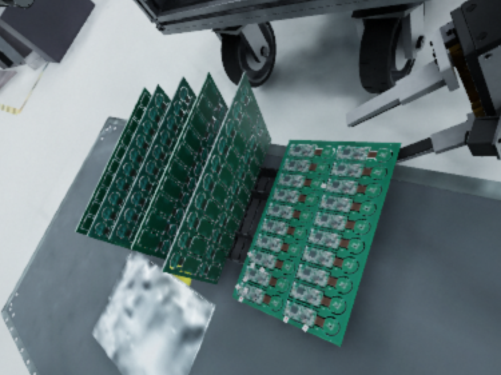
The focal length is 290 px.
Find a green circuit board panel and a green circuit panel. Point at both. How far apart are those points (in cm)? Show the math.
Green circuit board panel: pixel (262, 259), depth ≈ 35.4 cm
Green circuit panel: pixel (239, 139), depth ≈ 33.7 cm
Offset in the image plane ≈ 14.3 cm
Depth offset = 35.4 − 33.7 = 1.7 cm
Straight-line distance = √(offset in the image plane² + depth offset²) = √(14.3² + 1.7²) = 14.4 cm
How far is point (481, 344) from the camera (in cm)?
25.3
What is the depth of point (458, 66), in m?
0.214
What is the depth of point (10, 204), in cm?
140.4
